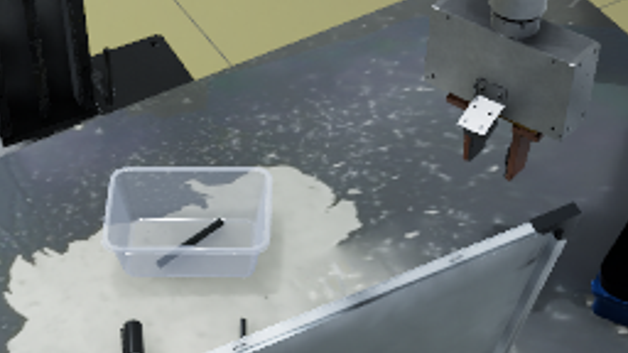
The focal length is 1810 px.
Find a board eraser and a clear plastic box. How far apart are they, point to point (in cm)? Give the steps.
Board eraser: at (619, 283), depth ~ 167.3 cm
Clear plastic box: at (168, 214), depth ~ 185.5 cm
Difference across the image ~ 41.5 cm
Depth difference = 185.5 - 167.3 = 18.2 cm
Straight-line distance = sqrt(difference across the image**2 + depth difference**2) = sqrt(41.5**2 + 18.2**2) = 45.3 cm
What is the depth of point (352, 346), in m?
1.462
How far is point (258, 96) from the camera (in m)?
1.976
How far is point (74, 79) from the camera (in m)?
2.443
